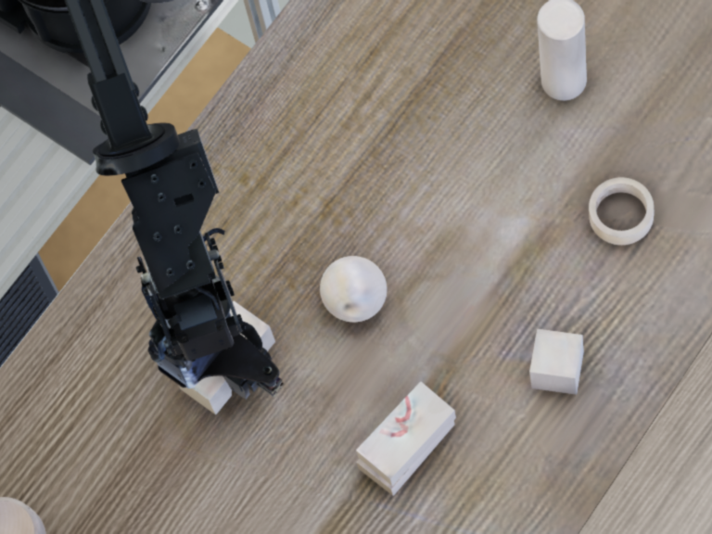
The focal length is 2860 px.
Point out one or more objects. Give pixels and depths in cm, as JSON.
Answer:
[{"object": "cube", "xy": [565, 350], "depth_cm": 178.0}, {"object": "flat wooden block", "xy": [367, 469], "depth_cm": 177.9}, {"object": "ring", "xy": [642, 193], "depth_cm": 182.9}, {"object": "wooden ball", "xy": [362, 294], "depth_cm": 179.7}, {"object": "wooden cylinder", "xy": [560, 71], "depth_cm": 183.2}]

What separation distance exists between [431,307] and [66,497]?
0.858 feet

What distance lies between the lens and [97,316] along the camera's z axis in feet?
6.065

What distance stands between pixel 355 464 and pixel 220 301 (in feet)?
0.546

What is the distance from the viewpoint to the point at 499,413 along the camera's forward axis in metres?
1.801

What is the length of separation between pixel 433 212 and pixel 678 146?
0.540 ft

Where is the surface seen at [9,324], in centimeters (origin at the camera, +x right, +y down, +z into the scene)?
(-28.6, 4.7, 236.8)

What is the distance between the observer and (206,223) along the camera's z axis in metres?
1.865

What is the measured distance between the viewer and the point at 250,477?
1.800 metres

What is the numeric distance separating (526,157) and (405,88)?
0.094m

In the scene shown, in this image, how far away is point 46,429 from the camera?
182.4cm

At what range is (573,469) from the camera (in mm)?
1783

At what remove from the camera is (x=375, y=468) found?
1767 millimetres

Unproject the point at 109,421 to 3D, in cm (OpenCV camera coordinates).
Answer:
(-15.7, 9.8, 182.2)

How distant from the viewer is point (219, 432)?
1813mm
